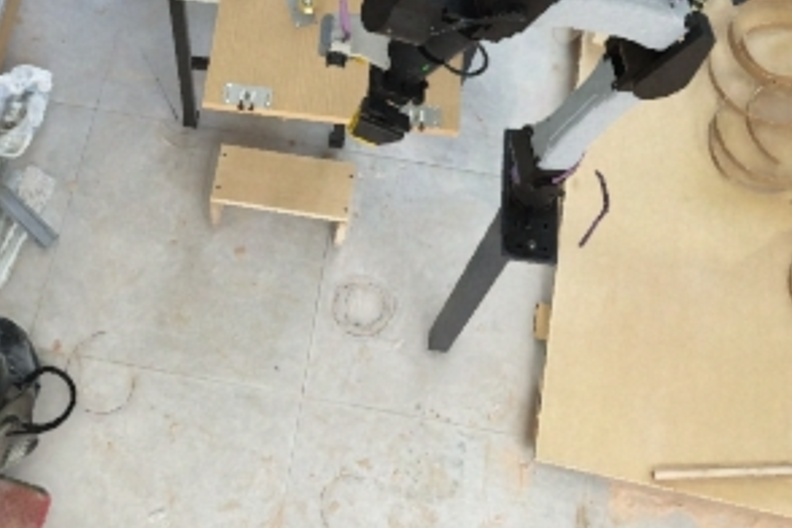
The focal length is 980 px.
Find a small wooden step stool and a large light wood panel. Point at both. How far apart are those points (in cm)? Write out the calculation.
Small wooden step stool: at (327, 200), depth ≈ 212.8 cm
Large light wood panel: at (699, 278), depth ≈ 214.6 cm
Offset in the image plane ≈ 83.0 cm
Depth offset = 214.6 - 212.8 = 1.8 cm
Straight-line distance = √(offset in the image plane² + depth offset²) = √(83.0² + 1.8²) = 83.0 cm
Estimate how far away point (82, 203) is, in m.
2.265
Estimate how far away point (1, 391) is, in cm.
197.0
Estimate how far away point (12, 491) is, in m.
1.988
